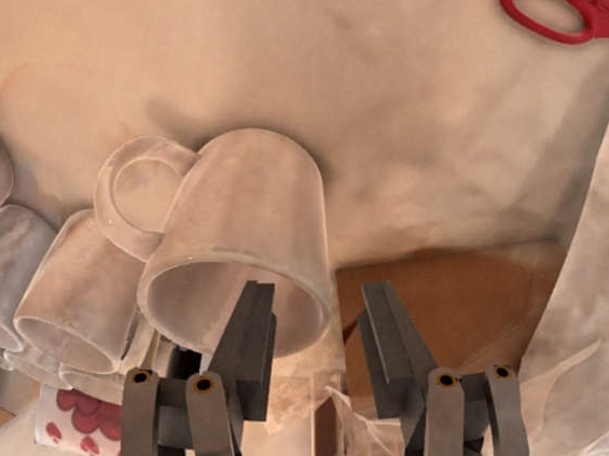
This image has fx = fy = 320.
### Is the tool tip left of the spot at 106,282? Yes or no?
no

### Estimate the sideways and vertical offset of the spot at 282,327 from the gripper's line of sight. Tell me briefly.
17 millimeters left and 22 millimeters down, then it's aligned.

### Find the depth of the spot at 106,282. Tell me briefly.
It's 171 millimeters away.

